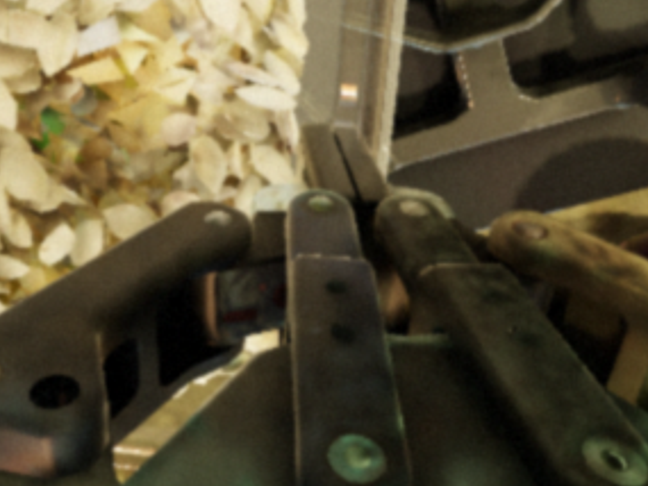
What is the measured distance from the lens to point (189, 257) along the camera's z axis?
11.0 cm

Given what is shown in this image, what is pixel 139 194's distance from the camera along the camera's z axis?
8.43 inches

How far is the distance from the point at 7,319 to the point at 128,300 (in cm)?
1.7

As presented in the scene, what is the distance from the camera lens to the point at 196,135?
20.8 centimetres

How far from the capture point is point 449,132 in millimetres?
352

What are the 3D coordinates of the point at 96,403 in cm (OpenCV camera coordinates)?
(-2.6, 1.8, 8.2)

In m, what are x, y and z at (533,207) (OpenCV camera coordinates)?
(0.108, -0.022, 0.407)

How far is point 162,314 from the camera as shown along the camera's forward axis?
0.12m

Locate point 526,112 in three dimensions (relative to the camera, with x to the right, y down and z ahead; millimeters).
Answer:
(92, -63, 349)

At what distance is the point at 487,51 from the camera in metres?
0.33

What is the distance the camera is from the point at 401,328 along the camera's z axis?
0.14 metres

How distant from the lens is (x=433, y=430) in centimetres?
9.1

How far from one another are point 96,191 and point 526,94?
0.719ft

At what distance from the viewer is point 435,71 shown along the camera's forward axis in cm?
36.3
